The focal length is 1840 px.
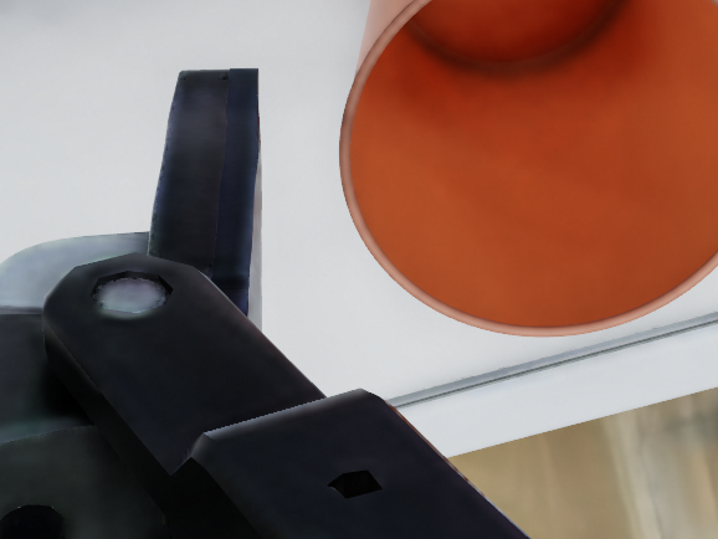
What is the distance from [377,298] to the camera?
24.0cm

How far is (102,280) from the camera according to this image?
0.124m

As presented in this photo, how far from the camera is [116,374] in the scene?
0.113 meters

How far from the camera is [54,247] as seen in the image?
0.138 metres

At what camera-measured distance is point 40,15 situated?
0.218 metres

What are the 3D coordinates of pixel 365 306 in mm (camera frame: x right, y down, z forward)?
(1, 5, 241)

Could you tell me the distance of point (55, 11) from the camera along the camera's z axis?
21.8 centimetres

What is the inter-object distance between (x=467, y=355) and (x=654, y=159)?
0.057 metres

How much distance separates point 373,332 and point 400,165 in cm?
5.2

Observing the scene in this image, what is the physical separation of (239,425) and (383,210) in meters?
0.083

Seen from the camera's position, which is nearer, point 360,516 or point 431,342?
point 360,516

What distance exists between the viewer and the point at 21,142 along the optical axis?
0.744 feet

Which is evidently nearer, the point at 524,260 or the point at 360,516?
the point at 360,516

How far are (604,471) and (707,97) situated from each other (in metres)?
0.215

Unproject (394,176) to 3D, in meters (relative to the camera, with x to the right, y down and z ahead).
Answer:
(0.004, -0.010, 0.192)

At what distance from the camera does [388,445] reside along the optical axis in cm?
10.1

